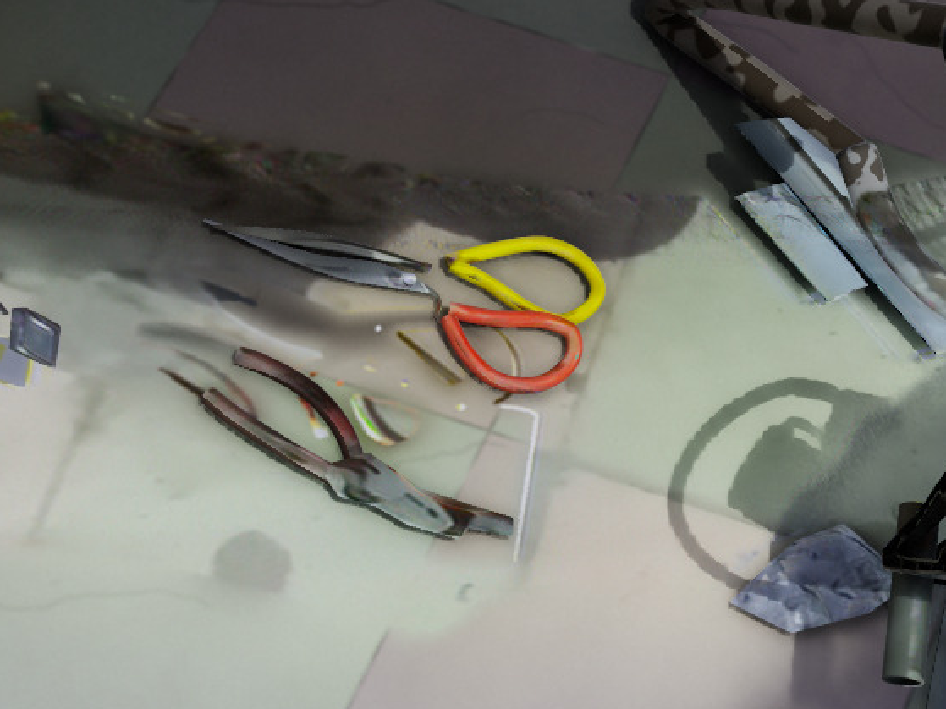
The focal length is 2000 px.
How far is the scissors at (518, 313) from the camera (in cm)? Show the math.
Physical span ≈ 9.0 cm
Edges: (448, 308), (586, 319)
Span in the image = √((586 − 448)² + (319 − 308)²) = 138 px
Distance from the camera = focal length × physical span / span in the image = 2000 × 9.0 / 138 = 130.4 cm
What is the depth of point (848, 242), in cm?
130.7
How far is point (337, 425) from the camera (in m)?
1.236
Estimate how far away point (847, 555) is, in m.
1.217
